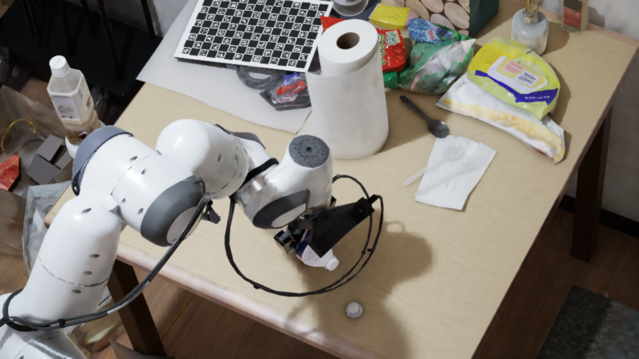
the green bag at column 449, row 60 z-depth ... 299 centimeters.
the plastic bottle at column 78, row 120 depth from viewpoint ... 266 centimeters.
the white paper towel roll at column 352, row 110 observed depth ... 278 centimeters.
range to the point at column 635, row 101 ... 323 centimeters.
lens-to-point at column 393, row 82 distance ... 300 centimeters.
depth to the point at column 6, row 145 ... 378 centimeters.
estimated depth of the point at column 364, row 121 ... 283 centimeters.
